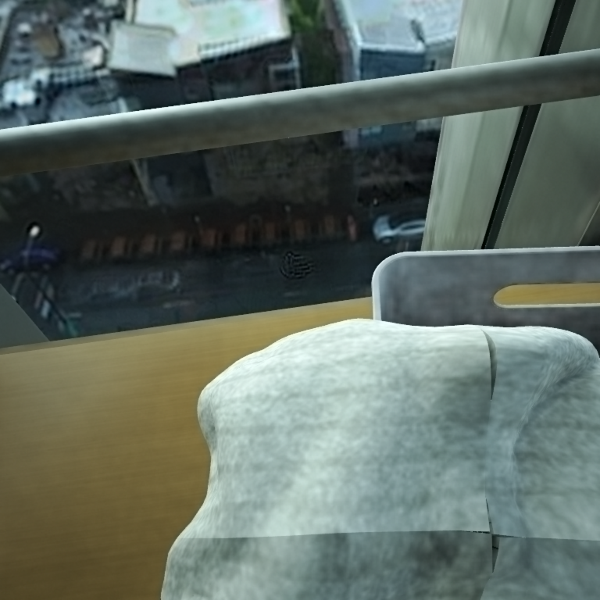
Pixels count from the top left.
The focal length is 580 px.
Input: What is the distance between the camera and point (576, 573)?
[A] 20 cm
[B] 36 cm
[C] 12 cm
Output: C
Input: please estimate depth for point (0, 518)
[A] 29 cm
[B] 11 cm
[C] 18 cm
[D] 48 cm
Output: D
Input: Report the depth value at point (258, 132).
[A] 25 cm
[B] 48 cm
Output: B
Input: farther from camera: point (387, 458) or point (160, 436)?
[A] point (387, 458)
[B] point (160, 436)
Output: B
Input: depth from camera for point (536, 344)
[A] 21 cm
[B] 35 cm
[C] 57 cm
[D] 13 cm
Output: D
